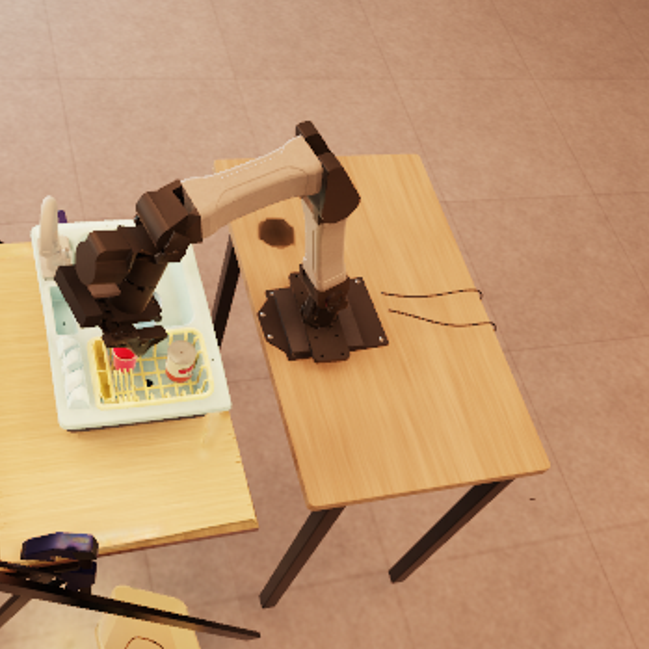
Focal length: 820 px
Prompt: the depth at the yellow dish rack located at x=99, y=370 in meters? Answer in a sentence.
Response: The yellow dish rack located at x=99, y=370 sits 1.26 m from the camera.

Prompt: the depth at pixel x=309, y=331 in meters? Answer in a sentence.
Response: Pixel x=309, y=331 sits 1.51 m from the camera.

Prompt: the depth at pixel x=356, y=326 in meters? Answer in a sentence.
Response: Pixel x=356, y=326 sits 1.55 m from the camera.

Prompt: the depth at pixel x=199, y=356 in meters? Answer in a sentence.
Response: Pixel x=199, y=356 sits 1.33 m from the camera.

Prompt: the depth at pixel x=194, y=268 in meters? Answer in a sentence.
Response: Pixel x=194, y=268 sits 1.42 m from the camera.

